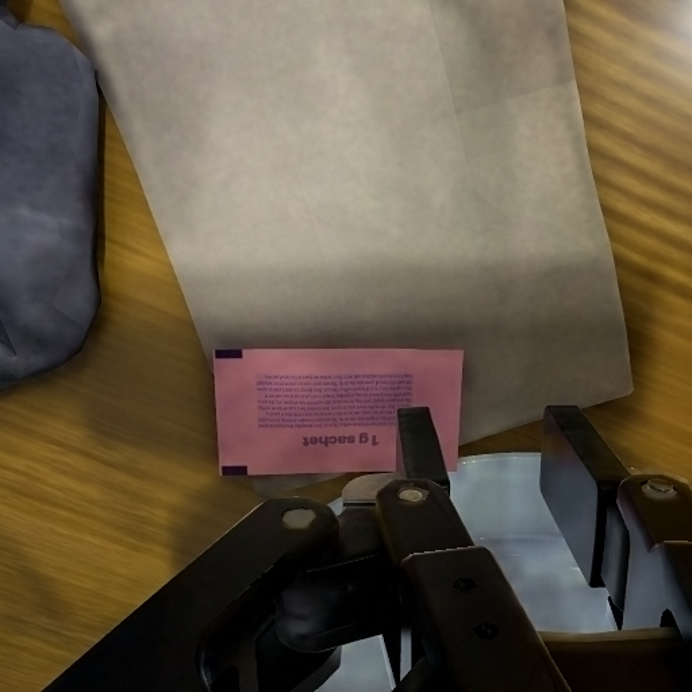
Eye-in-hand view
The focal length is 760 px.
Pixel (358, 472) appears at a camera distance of 203mm.
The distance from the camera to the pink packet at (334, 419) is 193mm.
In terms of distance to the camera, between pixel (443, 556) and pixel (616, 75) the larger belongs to pixel (616, 75).
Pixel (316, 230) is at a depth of 180mm.
